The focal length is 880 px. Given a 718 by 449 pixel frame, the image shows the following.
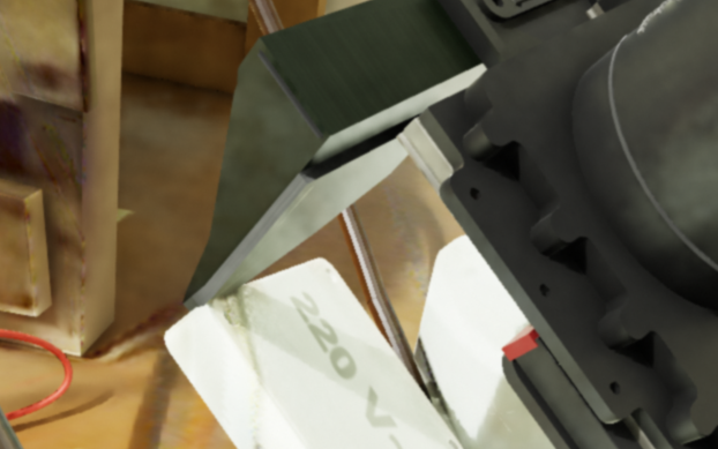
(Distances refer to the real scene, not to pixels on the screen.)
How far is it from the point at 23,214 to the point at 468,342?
18.8 centimetres

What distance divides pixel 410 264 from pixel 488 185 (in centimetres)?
41.4

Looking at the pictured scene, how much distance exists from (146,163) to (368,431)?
0.457 metres

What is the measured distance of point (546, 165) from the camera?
0.496 ft

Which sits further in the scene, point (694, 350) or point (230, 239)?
point (230, 239)

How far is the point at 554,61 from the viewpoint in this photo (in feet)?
0.547

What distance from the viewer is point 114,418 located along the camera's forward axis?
15.00 inches

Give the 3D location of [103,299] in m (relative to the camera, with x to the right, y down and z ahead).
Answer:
(-0.121, 0.036, 0.429)

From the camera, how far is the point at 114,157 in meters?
0.409

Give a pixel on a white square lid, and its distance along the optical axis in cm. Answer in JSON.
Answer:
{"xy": [273, 376], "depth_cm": 21.4}

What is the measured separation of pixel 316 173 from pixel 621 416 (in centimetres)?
7.3

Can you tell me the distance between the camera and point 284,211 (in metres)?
0.178

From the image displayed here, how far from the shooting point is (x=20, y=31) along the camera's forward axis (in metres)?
0.354

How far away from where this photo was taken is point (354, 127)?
16.7 cm

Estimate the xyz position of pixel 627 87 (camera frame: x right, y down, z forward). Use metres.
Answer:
(0.046, -0.024, 0.149)

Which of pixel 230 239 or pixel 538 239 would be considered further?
pixel 230 239

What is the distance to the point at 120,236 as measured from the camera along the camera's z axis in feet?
1.771
